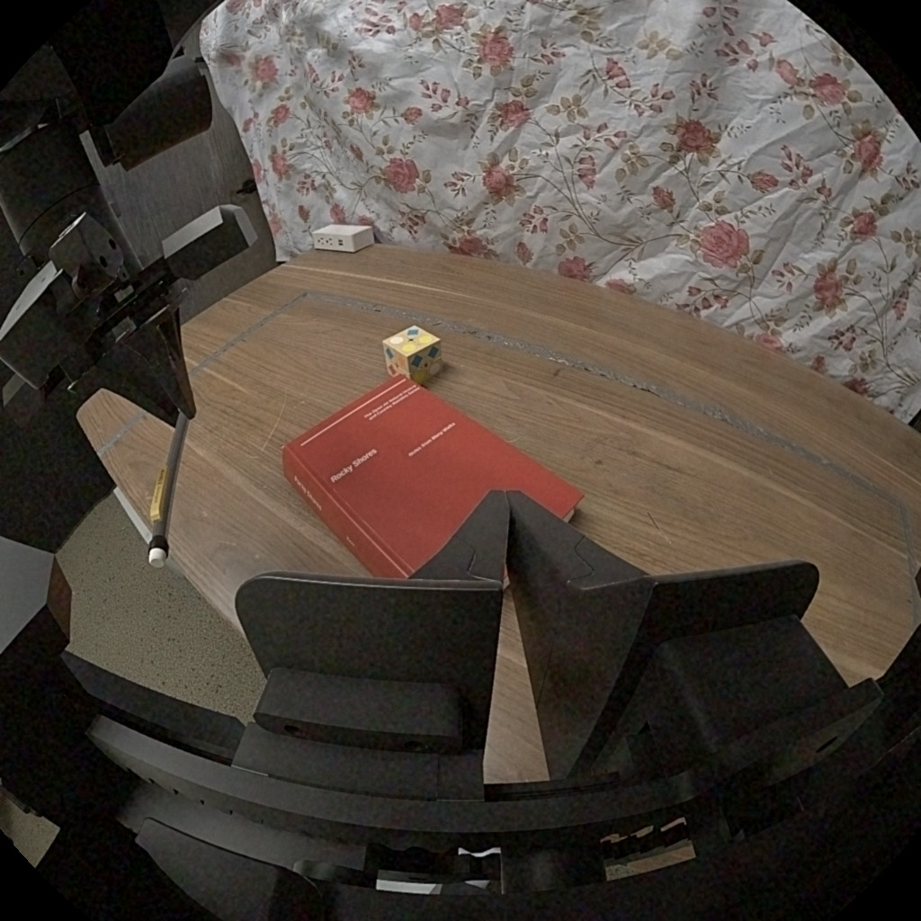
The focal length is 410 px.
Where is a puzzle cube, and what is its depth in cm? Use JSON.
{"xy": [423, 363], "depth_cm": 45.9}
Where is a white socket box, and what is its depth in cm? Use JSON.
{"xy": [347, 241], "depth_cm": 79.2}
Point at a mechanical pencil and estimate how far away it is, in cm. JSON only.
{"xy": [168, 478], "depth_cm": 17.1}
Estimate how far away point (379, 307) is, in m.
0.620
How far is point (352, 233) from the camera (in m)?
0.781
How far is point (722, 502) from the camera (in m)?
0.350
